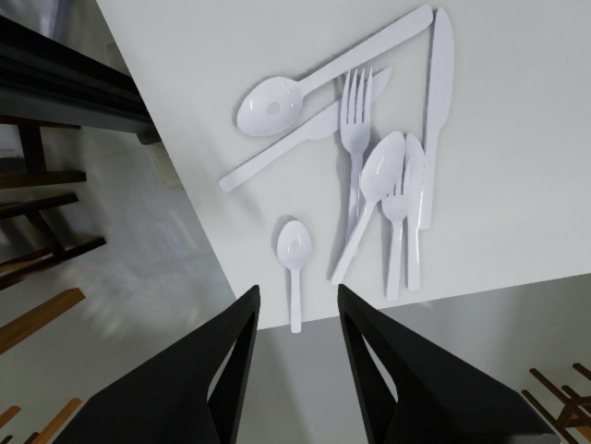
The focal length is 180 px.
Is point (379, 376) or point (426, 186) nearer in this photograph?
point (379, 376)

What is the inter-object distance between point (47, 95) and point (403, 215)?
0.534m

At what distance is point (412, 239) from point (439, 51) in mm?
145

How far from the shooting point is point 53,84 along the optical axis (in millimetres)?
275

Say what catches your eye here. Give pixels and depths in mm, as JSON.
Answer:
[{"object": "chair", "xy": [31, 269], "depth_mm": 720}, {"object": "white knife", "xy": [413, 276], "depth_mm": 188}, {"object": "white spoon", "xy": [287, 232], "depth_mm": 172}]

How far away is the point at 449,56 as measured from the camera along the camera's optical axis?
126 millimetres

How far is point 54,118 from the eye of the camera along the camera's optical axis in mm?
338

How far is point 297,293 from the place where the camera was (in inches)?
7.54

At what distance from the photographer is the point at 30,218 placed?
74.9cm

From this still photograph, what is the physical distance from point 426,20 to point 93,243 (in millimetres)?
1430

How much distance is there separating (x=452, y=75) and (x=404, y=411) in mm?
198

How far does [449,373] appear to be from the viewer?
43 mm

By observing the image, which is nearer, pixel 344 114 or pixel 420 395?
pixel 420 395

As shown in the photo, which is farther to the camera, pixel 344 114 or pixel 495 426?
pixel 344 114

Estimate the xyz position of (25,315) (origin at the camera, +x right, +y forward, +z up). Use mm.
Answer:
(-1393, 916, -483)

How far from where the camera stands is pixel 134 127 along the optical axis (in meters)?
0.473

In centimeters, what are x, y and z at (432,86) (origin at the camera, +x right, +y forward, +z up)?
(10.1, 13.1, 10.0)

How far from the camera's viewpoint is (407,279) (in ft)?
0.627
